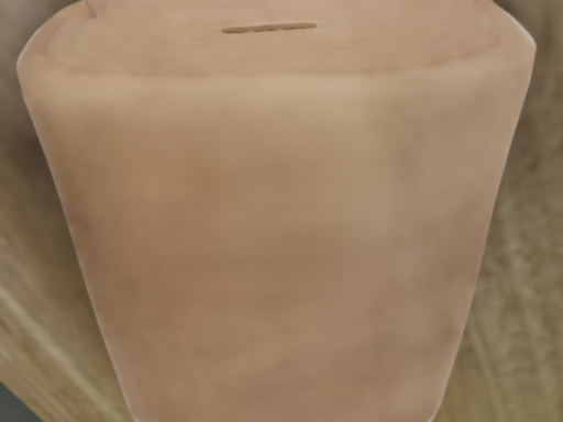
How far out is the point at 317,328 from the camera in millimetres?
94

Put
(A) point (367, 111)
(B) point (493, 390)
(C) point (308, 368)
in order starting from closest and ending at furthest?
(A) point (367, 111), (C) point (308, 368), (B) point (493, 390)

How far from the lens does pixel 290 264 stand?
8.5 centimetres

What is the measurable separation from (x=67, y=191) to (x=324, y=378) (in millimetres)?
50

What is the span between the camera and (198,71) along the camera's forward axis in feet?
0.230

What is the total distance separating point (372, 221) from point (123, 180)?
0.104 ft

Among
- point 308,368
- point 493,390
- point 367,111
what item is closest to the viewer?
point 367,111

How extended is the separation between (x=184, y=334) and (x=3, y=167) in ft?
0.152

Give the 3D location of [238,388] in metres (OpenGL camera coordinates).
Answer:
(-0.007, -0.030, -0.104)

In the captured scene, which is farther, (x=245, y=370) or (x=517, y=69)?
(x=245, y=370)

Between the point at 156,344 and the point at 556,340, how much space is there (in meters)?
0.094

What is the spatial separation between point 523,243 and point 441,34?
2.45 inches

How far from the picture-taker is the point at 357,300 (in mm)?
90

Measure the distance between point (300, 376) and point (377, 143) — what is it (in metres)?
0.046

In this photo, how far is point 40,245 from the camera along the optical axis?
123 mm

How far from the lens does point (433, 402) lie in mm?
114

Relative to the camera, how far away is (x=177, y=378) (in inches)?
4.06

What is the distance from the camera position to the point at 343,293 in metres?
0.089

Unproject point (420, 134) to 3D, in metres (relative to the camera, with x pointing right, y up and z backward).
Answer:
(0.016, 0.009, -0.072)

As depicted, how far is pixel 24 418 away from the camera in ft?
2.532

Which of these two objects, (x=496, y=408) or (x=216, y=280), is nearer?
(x=216, y=280)

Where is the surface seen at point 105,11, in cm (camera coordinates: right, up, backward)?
(-2.3, 2.6, -8.2)

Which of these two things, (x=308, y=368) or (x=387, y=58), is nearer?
(x=387, y=58)
